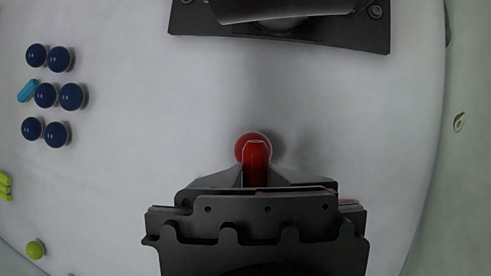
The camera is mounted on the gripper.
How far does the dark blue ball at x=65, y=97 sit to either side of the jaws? left by 20.4 centimetres
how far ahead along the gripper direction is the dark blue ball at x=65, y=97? approximately 6.3 centimetres
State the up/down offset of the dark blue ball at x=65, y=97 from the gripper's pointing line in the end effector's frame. up by 7.0 centimetres
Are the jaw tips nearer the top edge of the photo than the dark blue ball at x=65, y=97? no
